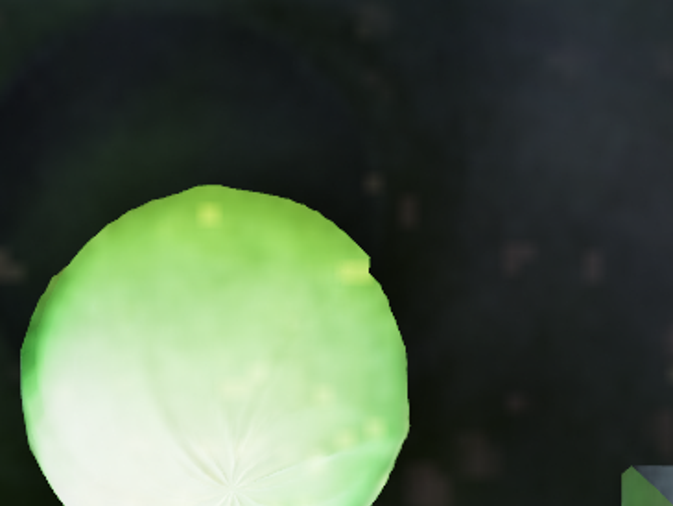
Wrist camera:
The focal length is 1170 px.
[request] Along the viewing direction, how far away is the toy cabbage @ x=284, y=405?
[reply] 15.9 cm.
[request] How far into the scene is pixel x=115, y=434, counting from the camera?
[reply] 15.9 cm.
[request] Is pixel x=312, y=333 more remote from the camera than pixel x=504, y=425? Yes or no?
[reply] No.
[request] Which is closer: pixel x=325, y=240, pixel x=236, y=82?
[reply] Pixel x=325, y=240.
